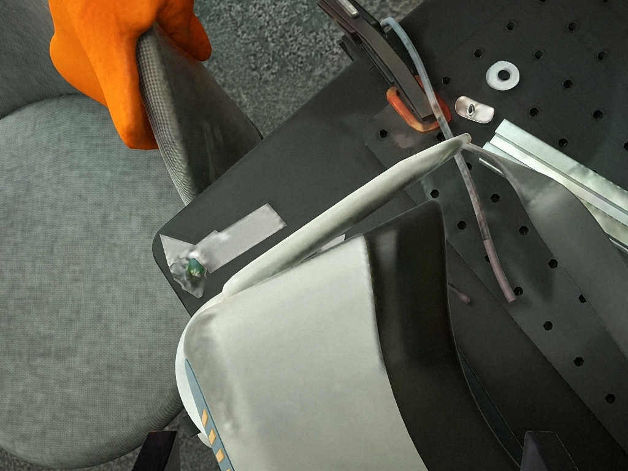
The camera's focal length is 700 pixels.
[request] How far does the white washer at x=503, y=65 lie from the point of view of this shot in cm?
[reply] 42.4cm
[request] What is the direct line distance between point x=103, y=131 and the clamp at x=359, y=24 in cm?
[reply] 52.5cm
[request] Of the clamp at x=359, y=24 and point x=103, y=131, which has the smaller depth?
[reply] the clamp at x=359, y=24
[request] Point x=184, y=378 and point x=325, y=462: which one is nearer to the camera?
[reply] point x=325, y=462
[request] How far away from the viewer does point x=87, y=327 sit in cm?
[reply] 81.7cm
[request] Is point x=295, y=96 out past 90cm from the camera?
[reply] yes
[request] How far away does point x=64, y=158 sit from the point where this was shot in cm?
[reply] 86.7cm
